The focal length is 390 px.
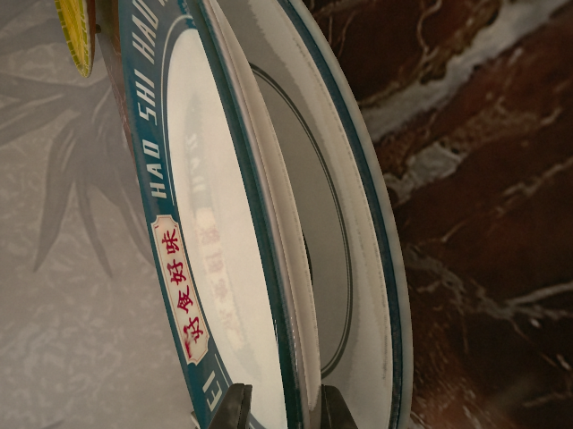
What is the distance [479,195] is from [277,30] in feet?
0.203

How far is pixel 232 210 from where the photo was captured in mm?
137

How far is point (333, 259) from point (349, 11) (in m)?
0.069

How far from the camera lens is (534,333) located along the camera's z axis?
77 millimetres

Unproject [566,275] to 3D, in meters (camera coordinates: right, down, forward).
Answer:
(0.050, 0.011, 0.070)

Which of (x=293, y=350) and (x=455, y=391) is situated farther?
(x=455, y=391)

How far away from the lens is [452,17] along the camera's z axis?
0.248 feet

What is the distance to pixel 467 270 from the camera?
87 mm

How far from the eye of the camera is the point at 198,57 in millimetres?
132

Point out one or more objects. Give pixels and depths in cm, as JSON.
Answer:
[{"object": "yellow round plate", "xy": [75, 35], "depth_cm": 37.6}]

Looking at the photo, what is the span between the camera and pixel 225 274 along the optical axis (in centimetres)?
16.4

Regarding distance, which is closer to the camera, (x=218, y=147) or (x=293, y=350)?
(x=293, y=350)

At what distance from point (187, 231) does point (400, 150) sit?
0.489 ft

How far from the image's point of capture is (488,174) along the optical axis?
7.7cm

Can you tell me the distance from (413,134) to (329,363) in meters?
0.085

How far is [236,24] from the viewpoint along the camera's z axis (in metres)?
0.122

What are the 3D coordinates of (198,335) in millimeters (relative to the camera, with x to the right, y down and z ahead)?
(-48, 66, 211)

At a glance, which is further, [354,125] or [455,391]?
[455,391]
